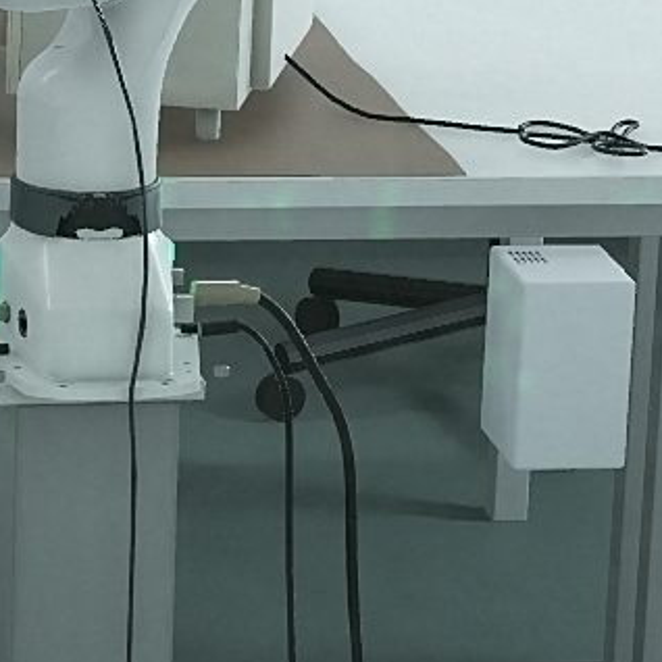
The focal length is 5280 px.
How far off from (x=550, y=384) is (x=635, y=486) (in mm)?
1108

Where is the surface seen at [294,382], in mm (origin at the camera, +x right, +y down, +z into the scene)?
(-43, 61, 6276)

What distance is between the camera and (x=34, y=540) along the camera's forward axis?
13.565 ft

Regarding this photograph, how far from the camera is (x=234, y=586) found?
5.68 m

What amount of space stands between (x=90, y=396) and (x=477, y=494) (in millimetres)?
2022

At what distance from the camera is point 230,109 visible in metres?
4.42

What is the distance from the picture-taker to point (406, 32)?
490.0 cm

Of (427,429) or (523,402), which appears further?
(427,429)

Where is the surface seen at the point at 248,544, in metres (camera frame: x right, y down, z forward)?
(-0.091, 0.235, 5.824)

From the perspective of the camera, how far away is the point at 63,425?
4.12 m

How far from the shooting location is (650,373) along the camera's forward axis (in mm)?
5296

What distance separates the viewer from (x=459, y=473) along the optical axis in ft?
20.07

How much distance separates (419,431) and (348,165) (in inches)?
75.11

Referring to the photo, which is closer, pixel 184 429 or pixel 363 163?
pixel 363 163

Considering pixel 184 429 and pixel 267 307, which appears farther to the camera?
pixel 184 429

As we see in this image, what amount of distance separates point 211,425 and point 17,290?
7.001ft

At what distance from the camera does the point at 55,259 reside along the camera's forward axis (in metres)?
4.10

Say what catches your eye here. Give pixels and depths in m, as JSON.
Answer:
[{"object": "black power cord", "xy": [625, 140], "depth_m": 4.486}]
